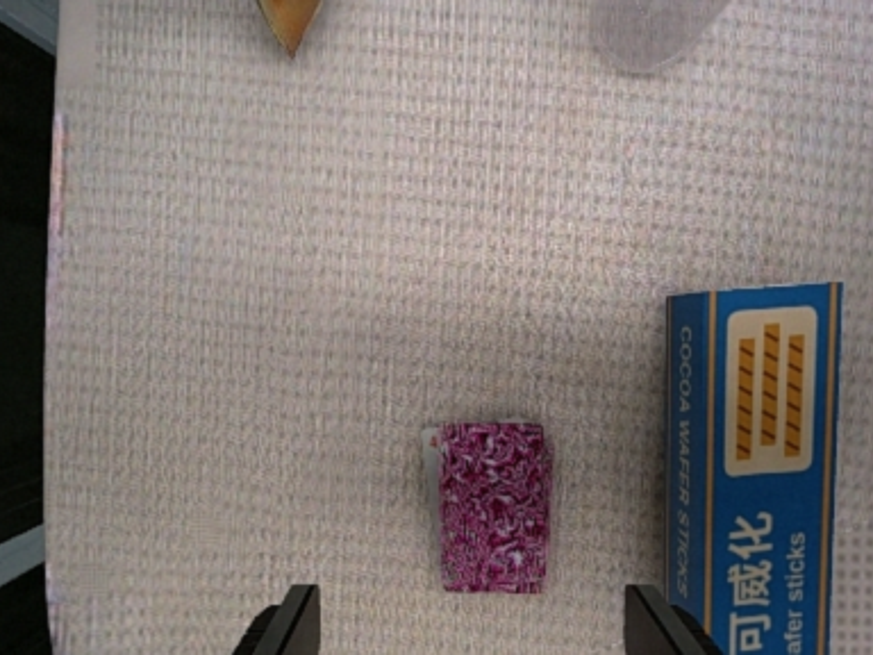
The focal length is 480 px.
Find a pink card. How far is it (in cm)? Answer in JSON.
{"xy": [471, 508], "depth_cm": 25.9}
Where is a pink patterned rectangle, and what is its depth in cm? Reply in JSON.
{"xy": [528, 590], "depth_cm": 26.4}
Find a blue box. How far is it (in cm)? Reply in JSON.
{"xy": [769, 471], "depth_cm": 22.3}
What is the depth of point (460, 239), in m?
0.264
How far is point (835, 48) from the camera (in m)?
0.257
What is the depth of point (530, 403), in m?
0.265
